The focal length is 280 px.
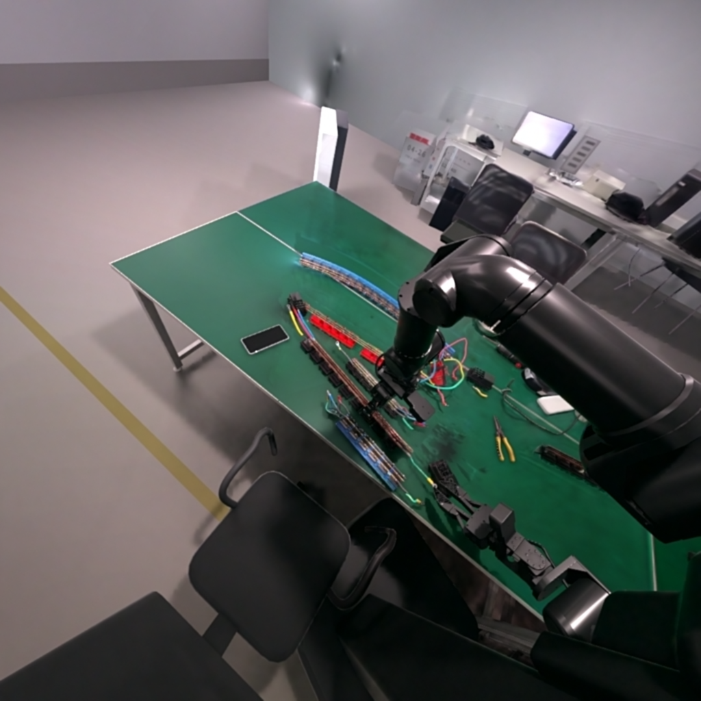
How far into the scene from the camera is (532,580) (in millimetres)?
566

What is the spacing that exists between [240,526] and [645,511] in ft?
3.30

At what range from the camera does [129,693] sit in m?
0.47

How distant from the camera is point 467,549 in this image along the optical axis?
77.8 cm

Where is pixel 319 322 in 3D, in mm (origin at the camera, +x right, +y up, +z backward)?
(-120, 106, -1091)

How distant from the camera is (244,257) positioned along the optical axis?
3.997 feet

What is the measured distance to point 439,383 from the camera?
99.6cm

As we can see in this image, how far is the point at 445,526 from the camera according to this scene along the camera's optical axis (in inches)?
31.43

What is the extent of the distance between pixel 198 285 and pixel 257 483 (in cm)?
76.4

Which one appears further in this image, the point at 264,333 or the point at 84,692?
the point at 264,333

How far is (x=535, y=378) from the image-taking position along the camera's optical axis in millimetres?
1127

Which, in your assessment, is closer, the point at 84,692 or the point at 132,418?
the point at 84,692

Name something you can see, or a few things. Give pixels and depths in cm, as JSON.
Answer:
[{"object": "blue curved rail", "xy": [363, 284], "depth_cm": 123.0}, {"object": "phone", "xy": [272, 338], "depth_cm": 100.9}]

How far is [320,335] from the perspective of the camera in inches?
42.34

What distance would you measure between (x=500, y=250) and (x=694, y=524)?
0.32 metres

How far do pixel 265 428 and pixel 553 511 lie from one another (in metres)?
0.97

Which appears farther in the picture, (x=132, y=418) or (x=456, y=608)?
(x=132, y=418)

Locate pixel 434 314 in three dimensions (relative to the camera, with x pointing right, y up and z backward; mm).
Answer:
(109, 47, -368)
